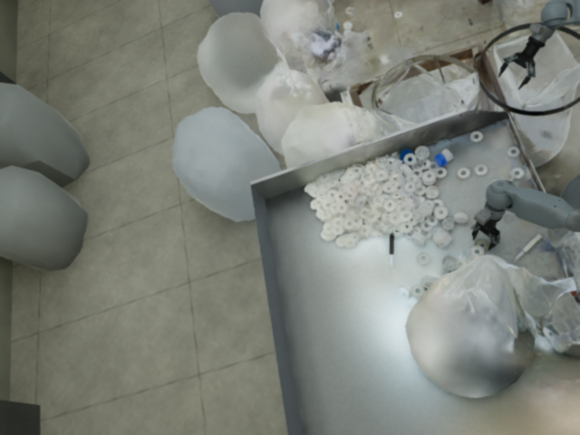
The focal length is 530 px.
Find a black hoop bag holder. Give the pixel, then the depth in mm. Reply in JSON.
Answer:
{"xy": [556, 111], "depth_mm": 2243}

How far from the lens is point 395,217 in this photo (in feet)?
7.448

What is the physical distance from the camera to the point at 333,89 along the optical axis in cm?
366.2

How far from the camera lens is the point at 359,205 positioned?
2.331m

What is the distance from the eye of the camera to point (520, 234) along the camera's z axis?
6.843 feet

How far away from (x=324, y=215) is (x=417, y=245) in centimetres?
43.7

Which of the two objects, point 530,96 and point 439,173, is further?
point 530,96

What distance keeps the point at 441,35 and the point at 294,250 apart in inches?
79.82

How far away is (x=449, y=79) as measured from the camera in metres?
3.375

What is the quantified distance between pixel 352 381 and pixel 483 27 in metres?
2.535

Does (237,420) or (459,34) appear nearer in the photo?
(237,420)

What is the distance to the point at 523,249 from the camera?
80.64 inches

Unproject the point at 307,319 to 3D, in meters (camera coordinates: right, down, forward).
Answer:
(0.075, 0.433, 2.248)

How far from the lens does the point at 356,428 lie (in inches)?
78.94

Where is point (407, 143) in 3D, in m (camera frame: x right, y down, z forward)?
(0.521, -0.328, 2.346)

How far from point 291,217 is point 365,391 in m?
0.851

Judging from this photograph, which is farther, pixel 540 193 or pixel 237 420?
pixel 237 420

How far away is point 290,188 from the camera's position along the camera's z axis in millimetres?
2518
